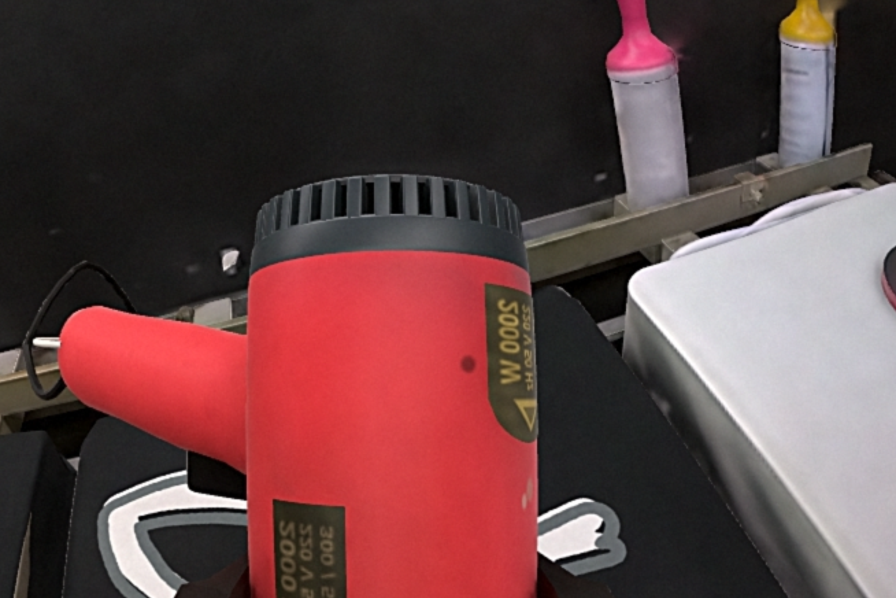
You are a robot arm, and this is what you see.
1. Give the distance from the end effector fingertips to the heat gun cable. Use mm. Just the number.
218
